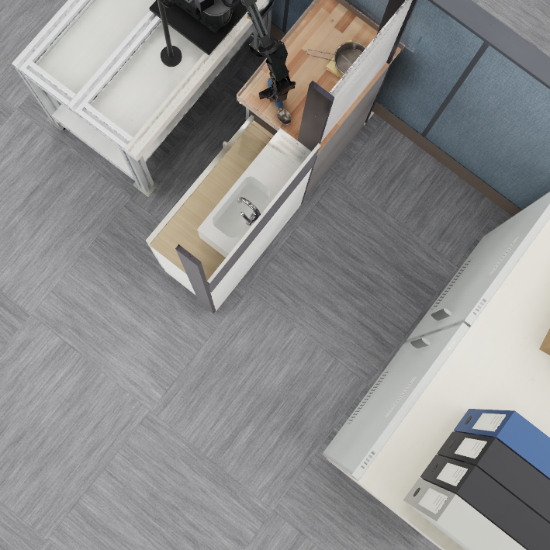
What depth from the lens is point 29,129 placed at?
103.05 inches

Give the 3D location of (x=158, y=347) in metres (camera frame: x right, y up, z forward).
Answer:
(-0.378, -0.234, 2.521)

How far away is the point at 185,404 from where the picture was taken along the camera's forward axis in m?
2.496

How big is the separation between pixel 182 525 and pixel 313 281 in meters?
0.879

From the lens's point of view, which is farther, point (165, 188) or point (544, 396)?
point (165, 188)

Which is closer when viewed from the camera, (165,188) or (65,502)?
(65,502)

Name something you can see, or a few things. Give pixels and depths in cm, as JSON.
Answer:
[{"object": "silver metal vessel", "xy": [343, 63], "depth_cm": 212.9}]

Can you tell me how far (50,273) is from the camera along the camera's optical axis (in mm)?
2544

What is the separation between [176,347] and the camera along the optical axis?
8.278ft

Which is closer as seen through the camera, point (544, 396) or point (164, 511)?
point (544, 396)

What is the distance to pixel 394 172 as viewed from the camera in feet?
8.688

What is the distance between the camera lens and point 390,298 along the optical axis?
2579mm

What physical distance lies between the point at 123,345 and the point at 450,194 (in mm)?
1207

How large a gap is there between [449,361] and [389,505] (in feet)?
1.179

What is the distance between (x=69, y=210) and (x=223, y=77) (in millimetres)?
695

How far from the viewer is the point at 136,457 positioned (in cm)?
246.4

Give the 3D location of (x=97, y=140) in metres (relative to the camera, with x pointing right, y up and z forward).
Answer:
(-0.557, 0.421, 2.423)

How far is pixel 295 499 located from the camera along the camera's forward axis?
246.4 centimetres
